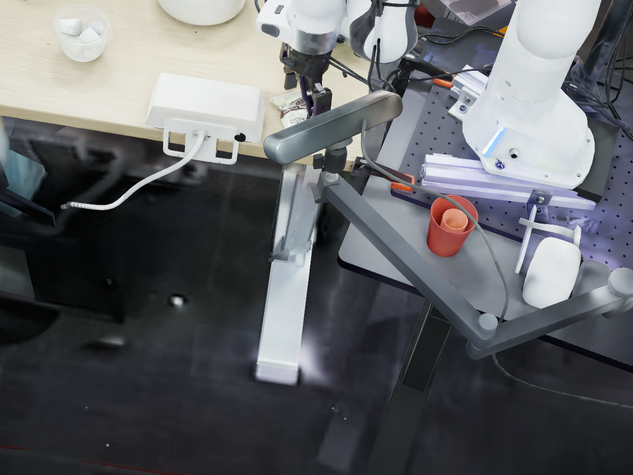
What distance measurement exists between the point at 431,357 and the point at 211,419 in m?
0.480

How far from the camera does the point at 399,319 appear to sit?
8.761 ft

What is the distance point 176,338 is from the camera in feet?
8.416

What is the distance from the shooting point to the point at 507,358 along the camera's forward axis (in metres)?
2.650

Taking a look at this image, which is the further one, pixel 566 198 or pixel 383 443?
pixel 383 443

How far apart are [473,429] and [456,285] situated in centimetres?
75.1

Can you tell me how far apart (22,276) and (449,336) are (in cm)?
95.0

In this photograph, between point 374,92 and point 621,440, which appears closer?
point 374,92

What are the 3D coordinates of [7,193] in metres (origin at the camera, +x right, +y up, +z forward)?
(-0.625, 0.089, 2.395)

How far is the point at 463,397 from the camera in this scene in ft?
8.453

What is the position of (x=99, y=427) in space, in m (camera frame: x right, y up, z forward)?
(-0.443, -0.387, 2.421)

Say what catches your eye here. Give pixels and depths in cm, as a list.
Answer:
- white rounded gadget (545, 255): 178.4 cm
- small clear container (92, 13): 198.9 cm
- white box (215, 109): 190.2 cm
- marshmallow (67, 26): 195.8 cm

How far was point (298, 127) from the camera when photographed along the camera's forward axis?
1350 mm

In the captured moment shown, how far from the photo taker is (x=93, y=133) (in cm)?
286.3

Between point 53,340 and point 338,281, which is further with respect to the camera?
point 338,281

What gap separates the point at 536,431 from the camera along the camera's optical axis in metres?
2.552

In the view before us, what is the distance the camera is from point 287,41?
1.834 m

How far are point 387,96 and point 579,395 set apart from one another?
56.28 inches
